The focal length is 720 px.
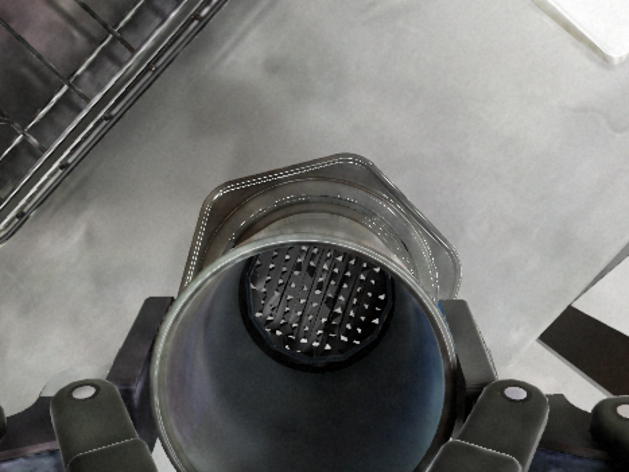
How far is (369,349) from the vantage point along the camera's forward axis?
274 millimetres

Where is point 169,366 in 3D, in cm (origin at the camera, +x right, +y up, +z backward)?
(-3.1, -2.8, -15.3)

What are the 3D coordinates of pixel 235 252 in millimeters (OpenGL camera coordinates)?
(-16, -3, -145)

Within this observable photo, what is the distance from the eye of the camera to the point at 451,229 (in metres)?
0.345

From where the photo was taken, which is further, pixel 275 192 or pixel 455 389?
pixel 275 192

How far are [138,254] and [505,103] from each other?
0.189m

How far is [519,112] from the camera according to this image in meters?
0.339

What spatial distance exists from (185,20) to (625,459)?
0.665 ft

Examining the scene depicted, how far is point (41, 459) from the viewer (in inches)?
4.92

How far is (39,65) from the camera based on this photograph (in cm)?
31.0

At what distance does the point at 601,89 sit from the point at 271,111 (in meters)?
0.156

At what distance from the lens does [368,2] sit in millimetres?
335

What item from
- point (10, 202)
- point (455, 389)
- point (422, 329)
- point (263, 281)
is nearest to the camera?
point (455, 389)

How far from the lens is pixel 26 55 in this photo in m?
0.310

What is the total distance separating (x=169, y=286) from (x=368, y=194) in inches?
5.36

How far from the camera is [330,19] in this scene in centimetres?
33.6

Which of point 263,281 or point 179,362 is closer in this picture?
point 179,362

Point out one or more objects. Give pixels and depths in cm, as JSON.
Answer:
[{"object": "dark gray cup", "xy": [290, 416], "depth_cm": 21.6}]
